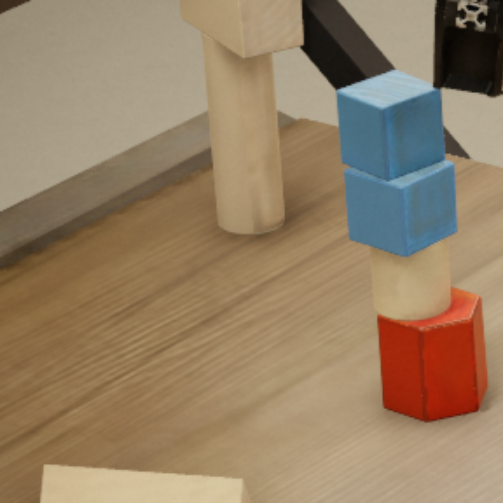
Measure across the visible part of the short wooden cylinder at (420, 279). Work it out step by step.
Real size ≈ 3.0 cm
Opposite edges: (372, 283), (450, 278)
Size in the image = √((450 - 372)² + (283 - 278)²) = 78 px
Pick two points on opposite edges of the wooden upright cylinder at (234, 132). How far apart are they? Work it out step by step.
Real size ≈ 2.9 cm
Opposite edges: (209, 135), (277, 129)
Size in the image = √((277 - 209)² + (135 - 129)²) = 68 px
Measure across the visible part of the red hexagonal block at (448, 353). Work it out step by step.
Real size ≈ 4.1 cm
Opposite edges: (381, 358), (485, 351)
Size in the image = √((485 - 381)² + (358 - 351)²) = 104 px
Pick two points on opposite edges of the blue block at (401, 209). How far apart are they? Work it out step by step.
Real size ≈ 4.1 cm
Opposite edges: (347, 214), (455, 206)
Size in the image = √((455 - 347)² + (214 - 206)²) = 108 px
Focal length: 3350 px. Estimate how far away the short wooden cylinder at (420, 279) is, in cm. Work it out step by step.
Depth = focal length · real size / size in the image = 3350 · 3.0 / 78 = 128.8 cm
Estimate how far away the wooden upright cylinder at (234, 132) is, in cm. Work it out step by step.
Depth = focal length · real size / size in the image = 3350 · 2.9 / 68 = 142.9 cm
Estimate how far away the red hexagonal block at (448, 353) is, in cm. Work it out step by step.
Depth = focal length · real size / size in the image = 3350 · 4.1 / 104 = 132.1 cm
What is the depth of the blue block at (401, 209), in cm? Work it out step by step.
Depth = focal length · real size / size in the image = 3350 · 4.1 / 108 = 127.2 cm
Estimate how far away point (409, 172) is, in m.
1.249
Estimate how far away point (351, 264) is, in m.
1.421
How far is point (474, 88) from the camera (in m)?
1.182
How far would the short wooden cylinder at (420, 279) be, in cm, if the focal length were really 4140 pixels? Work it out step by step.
Depth = focal length · real size / size in the image = 4140 · 3.0 / 78 = 159.2 cm
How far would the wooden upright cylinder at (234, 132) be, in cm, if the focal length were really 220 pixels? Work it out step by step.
Depth = focal length · real size / size in the image = 220 · 2.9 / 68 = 9.4 cm
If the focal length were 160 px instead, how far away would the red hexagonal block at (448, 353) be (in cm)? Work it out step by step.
Depth = focal length · real size / size in the image = 160 · 4.1 / 104 = 6.3 cm
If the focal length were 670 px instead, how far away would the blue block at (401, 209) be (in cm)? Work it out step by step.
Depth = focal length · real size / size in the image = 670 · 4.1 / 108 = 25.4 cm
